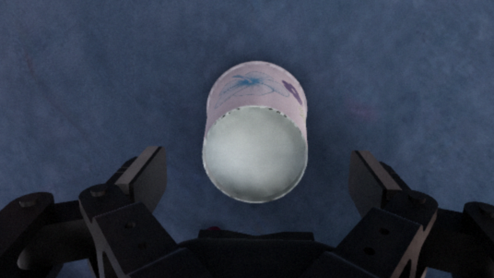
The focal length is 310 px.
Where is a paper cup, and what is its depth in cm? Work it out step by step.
Position in the image: (273, 103)
Edge pixels: (204, 132), (306, 132)
Span in pixels = 306 - 204 = 102 px
Actual span ~ 5.0 cm
Distance from the camera = focal length * actual span / span in pixels = 310 * 5.0 / 102 = 15.2 cm
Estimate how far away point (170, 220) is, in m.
0.257
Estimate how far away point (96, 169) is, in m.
0.247
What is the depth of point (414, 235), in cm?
7.4
